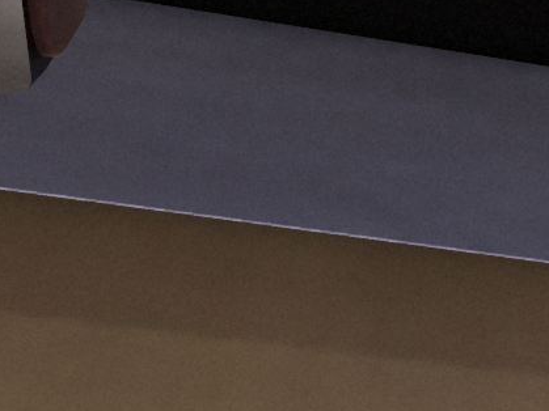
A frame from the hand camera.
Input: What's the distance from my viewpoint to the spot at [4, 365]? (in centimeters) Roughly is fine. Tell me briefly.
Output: It's about 29 centimeters away.
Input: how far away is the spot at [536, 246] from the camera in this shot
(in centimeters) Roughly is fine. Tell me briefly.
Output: Roughly 24 centimeters from the viewpoint.
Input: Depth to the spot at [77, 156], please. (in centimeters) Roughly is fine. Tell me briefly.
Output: Roughly 24 centimeters.
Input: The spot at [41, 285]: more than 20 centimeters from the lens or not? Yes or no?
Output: Yes
